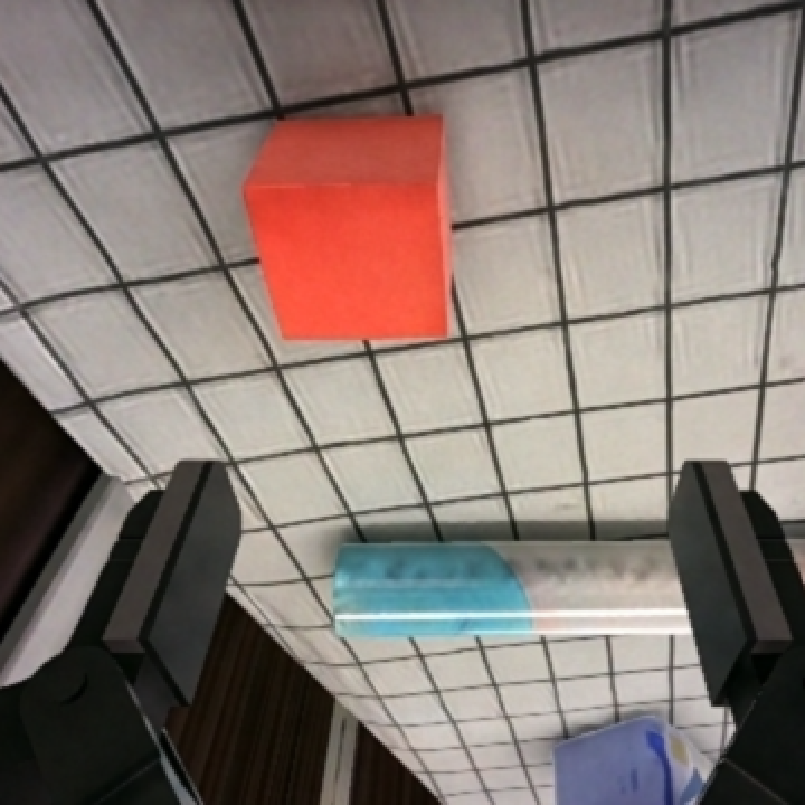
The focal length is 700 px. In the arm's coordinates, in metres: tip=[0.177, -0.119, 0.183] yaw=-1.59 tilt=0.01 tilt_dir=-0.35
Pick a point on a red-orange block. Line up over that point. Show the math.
Red-orange block: at (352, 184)
Spot straight below the gripper: (461, 195)
Offset right in the image: about -0.026 m
Offset up in the image: about 0.024 m
Image right, in the arm's axes = (cos(yaw), sin(yaw)) = (cos(-1.59), sin(-1.59)) = (-0.019, -1.000)
Image up, in the arm's axes = (-sin(yaw), cos(yaw)) = (1.000, -0.019)
Move = offset right * image right + offset up * image up = -0.026 * (-0.019, -1.000) + 0.024 * (1.000, -0.019) = (0.024, 0.026) m
Target = tip + move = (0.177, -0.119) + (0.024, 0.026) = (0.201, -0.093) m
Distance to move = sqrt(0.024^2 + 0.026^2) = 0.035 m
Lined up before moving (within 0.02 m)? 0.035 >= 0.02, so no
